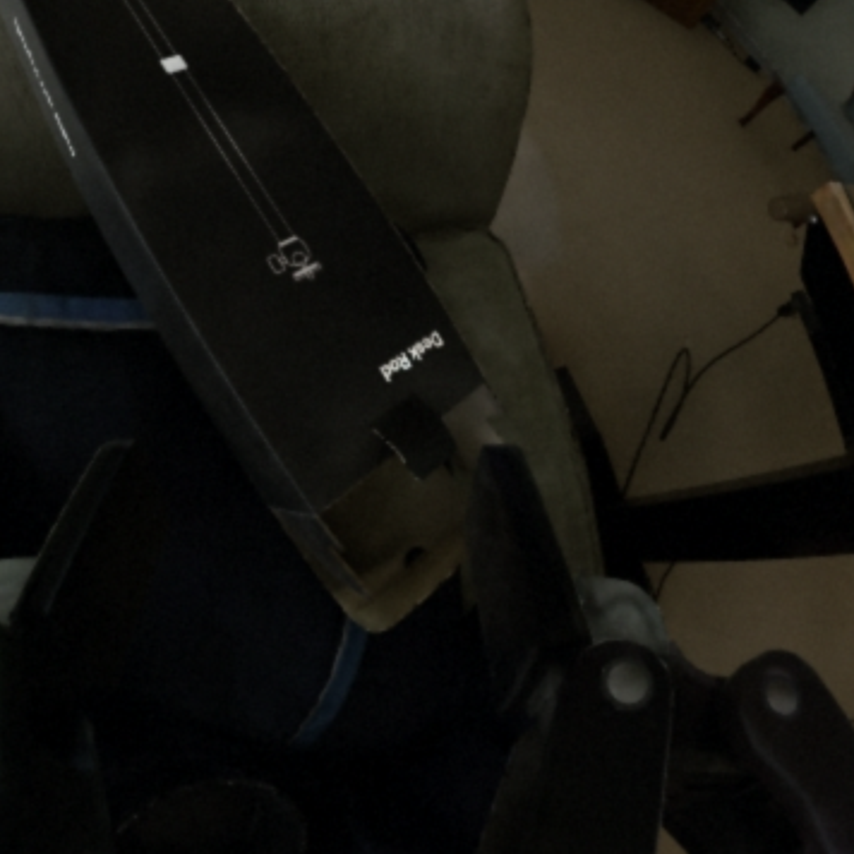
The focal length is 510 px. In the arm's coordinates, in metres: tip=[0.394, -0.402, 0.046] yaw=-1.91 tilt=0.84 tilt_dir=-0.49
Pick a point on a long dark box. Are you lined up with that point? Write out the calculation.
Long dark box: at (377, 394)
Where the gripper would land if lowered vertically: (288, 504)
Gap right in the picture ≈ 0.028 m
Gap up in the picture ≈ 0.037 m
Picture right, in the arm's axes = (cos(yaw), sin(yaw)) = (cos(-1.91), sin(-1.91)) = (-0.333, -0.943)
Picture up, in the arm's axes = (-sin(yaw), cos(yaw)) = (0.943, -0.333)
Move = gap right · picture right + gap up · picture up = 0.028 · (-0.333, -0.943) + 0.037 · (0.943, -0.333) = (0.026, -0.039) m
Target = tip + move = (0.394, -0.402) + (0.026, -0.039) = (0.420, -0.441) m
Length of the move = √(0.026² + (-0.039)²) = 0.047 m
Lined up (within 0.02 m)? 0.047 ≥ 0.02, so no
